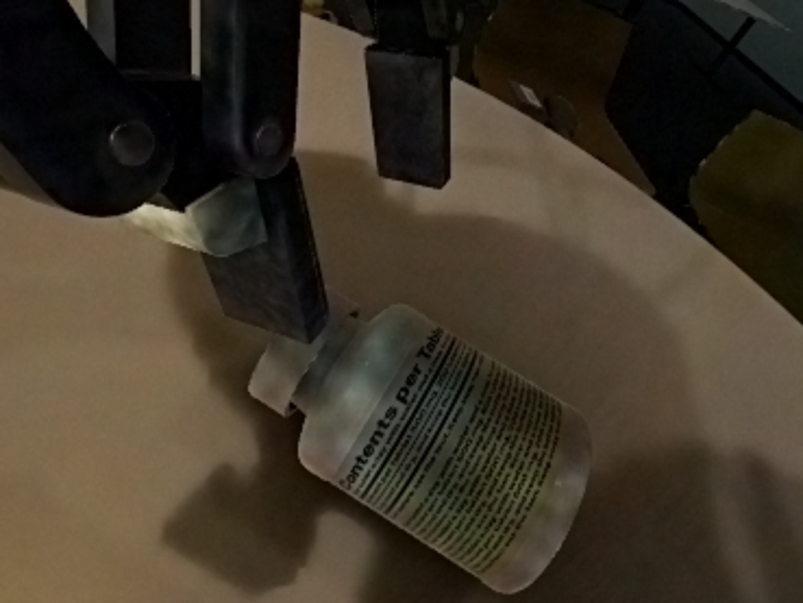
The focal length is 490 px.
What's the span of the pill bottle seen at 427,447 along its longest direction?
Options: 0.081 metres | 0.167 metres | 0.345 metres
0.081 metres
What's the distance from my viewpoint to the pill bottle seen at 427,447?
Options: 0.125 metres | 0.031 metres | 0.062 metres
0.125 metres
